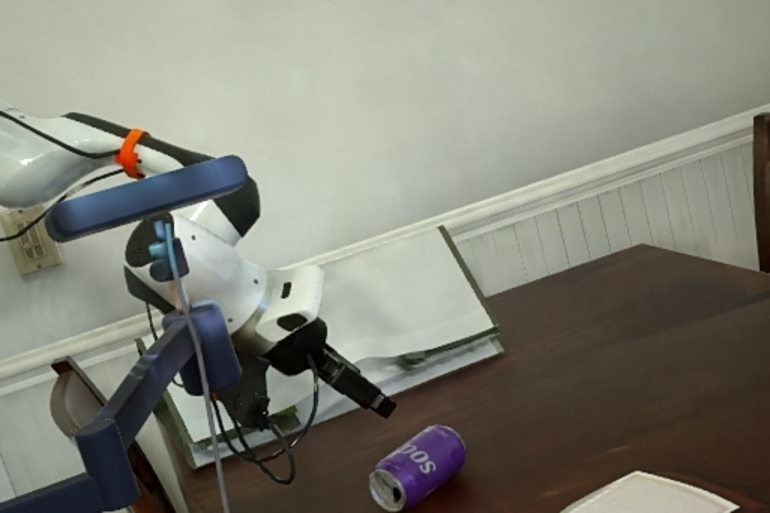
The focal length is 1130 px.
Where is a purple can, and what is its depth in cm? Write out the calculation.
Pixel: (413, 476)
Opposite edges: (374, 499), (460, 438)
Apparent size = √((460 - 374)² + (499 - 438)²) = 105 px
Real size ≈ 13.0 cm
Depth = focal length × real size / apparent size = 1130 × 13.0 / 105 = 139.9 cm
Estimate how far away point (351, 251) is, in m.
2.047
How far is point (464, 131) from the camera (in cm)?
207.4
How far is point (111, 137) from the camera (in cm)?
127.6
